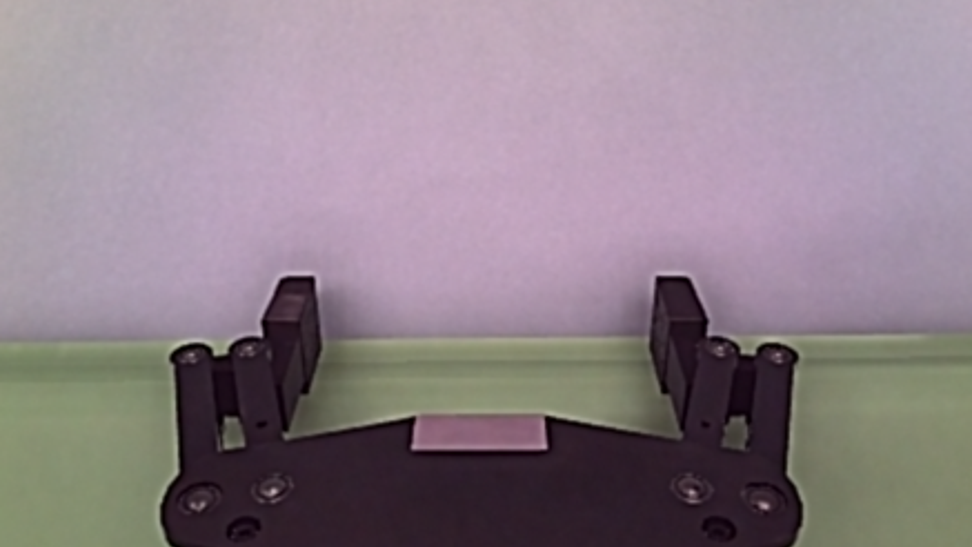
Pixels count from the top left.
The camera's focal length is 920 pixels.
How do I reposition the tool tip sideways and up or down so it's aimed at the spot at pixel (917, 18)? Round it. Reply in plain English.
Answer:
Slide 4in right and 2in up.
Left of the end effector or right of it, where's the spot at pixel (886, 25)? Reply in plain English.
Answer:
Looks like right.
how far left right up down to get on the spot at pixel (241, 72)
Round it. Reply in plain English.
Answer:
Needs 2in left and 2in up to point at the spot at pixel (241, 72).
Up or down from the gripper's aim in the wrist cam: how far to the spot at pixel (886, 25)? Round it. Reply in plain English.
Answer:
Estimate: 2in up.
